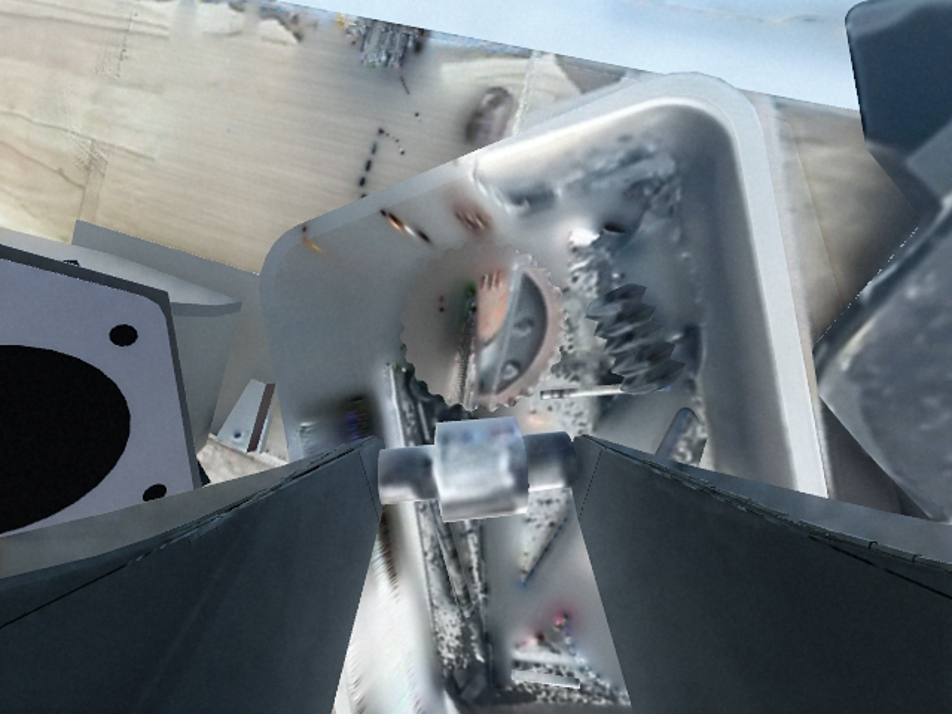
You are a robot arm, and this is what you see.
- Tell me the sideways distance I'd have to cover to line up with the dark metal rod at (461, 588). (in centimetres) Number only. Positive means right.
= -0.8
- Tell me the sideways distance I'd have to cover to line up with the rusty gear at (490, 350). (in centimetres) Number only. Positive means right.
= 0.7
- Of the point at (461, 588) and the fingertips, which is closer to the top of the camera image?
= the fingertips
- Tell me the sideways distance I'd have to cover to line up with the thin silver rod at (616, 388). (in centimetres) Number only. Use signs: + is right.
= 6.6
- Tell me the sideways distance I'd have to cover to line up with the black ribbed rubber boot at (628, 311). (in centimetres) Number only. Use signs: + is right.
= 6.3
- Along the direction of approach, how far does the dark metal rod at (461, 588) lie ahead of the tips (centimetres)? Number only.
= 2.8
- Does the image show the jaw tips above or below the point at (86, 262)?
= below
